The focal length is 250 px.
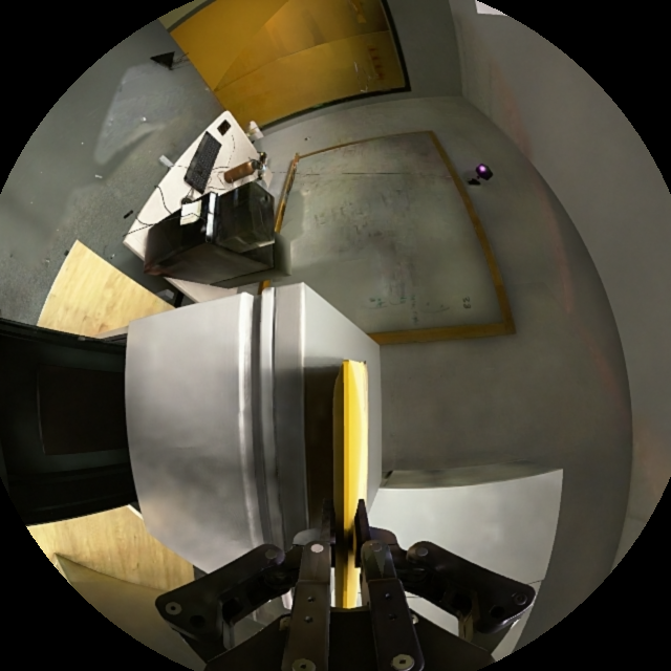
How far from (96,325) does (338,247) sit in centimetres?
114.4

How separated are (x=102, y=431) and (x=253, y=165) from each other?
1.46 meters

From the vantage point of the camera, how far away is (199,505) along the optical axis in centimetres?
22.1

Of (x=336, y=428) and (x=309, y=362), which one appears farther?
(x=309, y=362)

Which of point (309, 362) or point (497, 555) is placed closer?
point (309, 362)

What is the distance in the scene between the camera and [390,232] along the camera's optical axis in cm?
121.6

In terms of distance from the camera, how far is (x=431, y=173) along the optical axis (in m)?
1.29

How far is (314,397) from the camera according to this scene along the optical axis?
8.70 inches

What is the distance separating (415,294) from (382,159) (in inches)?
45.63

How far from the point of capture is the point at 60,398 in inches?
10.69

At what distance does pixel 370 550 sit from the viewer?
7.6 cm

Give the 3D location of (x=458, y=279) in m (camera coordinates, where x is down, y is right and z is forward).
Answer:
(-0.252, 0.553, 1.013)

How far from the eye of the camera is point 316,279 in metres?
1.25

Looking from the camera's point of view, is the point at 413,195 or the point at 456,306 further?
the point at 413,195

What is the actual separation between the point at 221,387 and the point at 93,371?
1.438ft

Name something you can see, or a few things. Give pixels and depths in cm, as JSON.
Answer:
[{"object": "black box", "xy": [245, 222], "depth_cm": 64.0}, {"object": "yellow padded envelope", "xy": [351, 472], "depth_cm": 10.2}, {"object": "computer", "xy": [168, 249], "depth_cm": 70.4}, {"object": "keyboard", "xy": [201, 161], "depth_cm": 101.2}]

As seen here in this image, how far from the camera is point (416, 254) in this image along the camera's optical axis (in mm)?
1123

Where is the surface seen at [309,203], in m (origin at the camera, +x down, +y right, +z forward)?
(-0.874, -0.171, 1.503)
